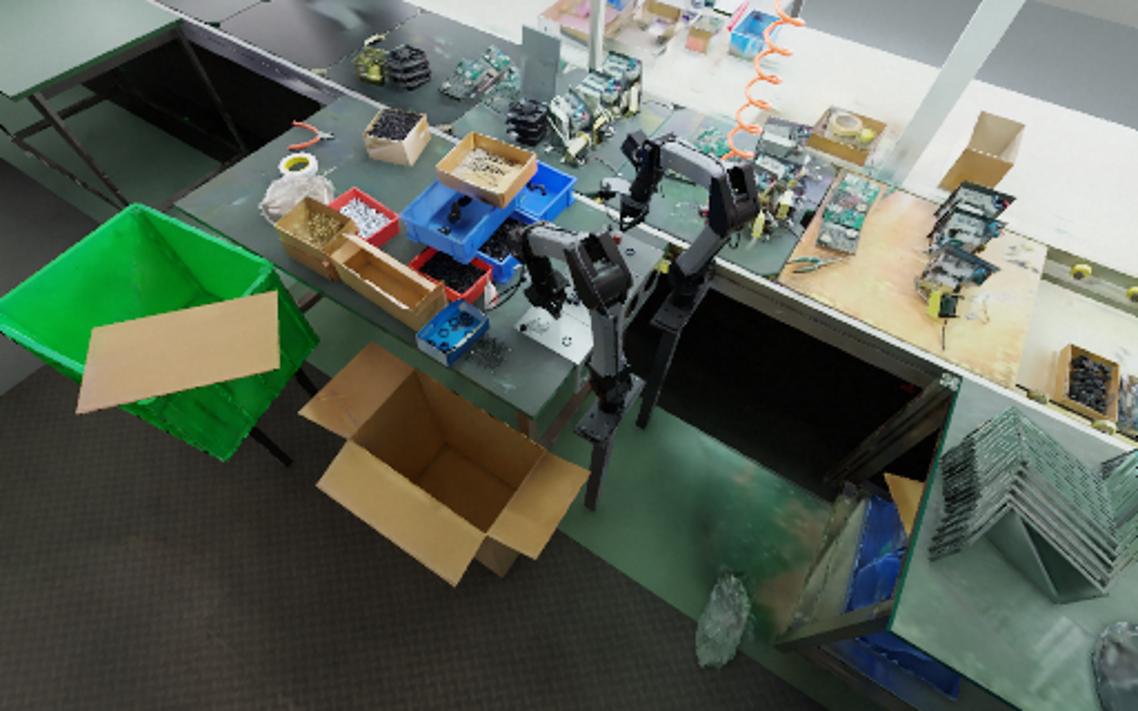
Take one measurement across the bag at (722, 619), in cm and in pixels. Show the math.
Real size ≈ 31.4 cm
Edge pixels: (707, 666), (739, 571)
Size in the image = √((739 - 707)² + (666 - 571)²) = 100 px
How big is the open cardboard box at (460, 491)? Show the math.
Real size ≈ 76.4 cm
Edge pixels: (309, 400), (546, 543)
Size in the image = √((546 - 309)² + (543 - 400)²) = 277 px
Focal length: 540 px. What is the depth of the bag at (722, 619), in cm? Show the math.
Distance = focal length × real size / size in the image = 540 × 31.4 / 100 = 169.6 cm
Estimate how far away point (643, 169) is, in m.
1.31
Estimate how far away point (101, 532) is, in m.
1.85
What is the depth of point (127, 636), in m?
1.69
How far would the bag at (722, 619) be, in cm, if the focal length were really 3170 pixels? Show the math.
Distance = focal length × real size / size in the image = 3170 × 31.4 / 100 = 995.4 cm
